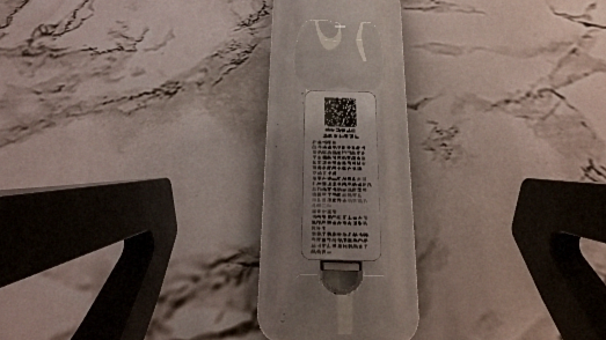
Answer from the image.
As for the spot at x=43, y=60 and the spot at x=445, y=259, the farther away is the spot at x=43, y=60.
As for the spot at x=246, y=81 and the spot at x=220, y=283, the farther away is the spot at x=246, y=81.
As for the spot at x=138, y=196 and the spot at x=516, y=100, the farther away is the spot at x=516, y=100.
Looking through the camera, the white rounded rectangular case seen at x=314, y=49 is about 14.5 centimetres away.
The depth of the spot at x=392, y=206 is 12.8 centimetres.
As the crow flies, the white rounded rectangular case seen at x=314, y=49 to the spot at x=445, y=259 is 9.0 centimetres.
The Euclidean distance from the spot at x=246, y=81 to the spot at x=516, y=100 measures 11.0 centimetres.
